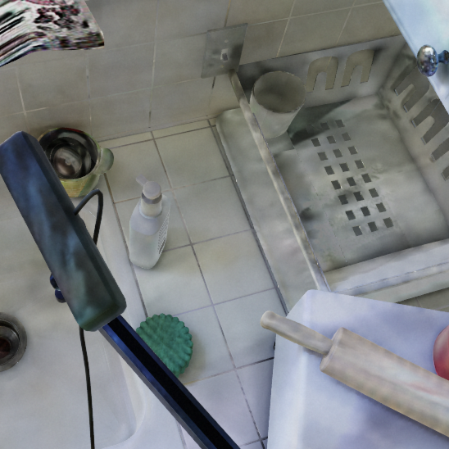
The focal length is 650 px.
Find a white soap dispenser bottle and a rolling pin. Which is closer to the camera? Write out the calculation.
White soap dispenser bottle: at (146, 231), depth ~ 96.3 cm
Rolling pin: at (432, 403), depth ~ 75.2 cm
Compare the depths: 75.2 < 96.3
Closer to the camera: rolling pin
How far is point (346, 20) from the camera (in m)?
1.09
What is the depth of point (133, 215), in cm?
97.1
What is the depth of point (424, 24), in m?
0.66
